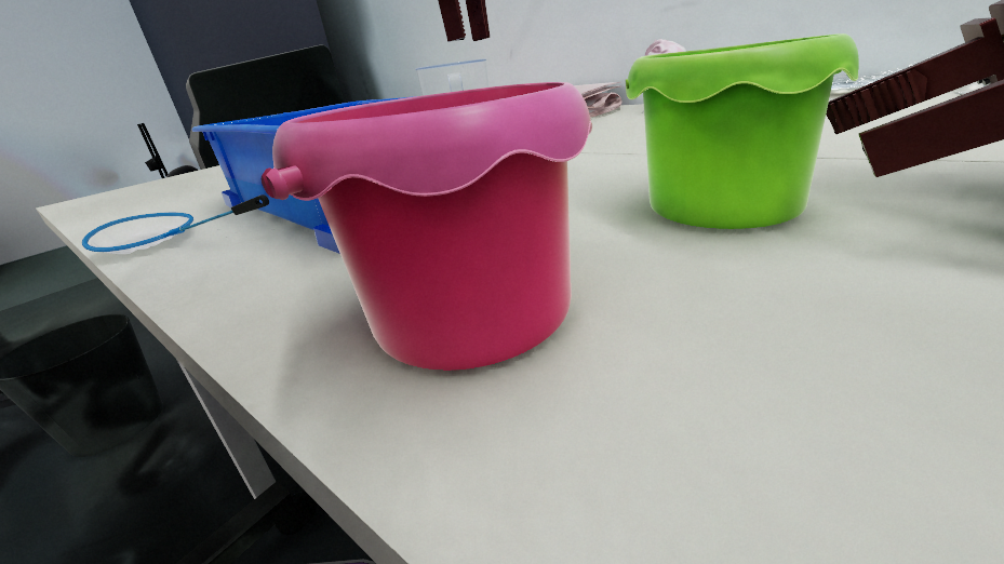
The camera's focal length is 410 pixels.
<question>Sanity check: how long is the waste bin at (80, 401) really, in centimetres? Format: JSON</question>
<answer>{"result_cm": 37.3}</answer>
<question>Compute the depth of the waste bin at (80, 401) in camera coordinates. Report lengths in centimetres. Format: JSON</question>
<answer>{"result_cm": 103.4}</answer>
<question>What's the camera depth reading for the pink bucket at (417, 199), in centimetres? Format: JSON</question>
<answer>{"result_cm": 12.3}</answer>
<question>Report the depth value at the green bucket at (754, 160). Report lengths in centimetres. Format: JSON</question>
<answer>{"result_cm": 21.8}</answer>
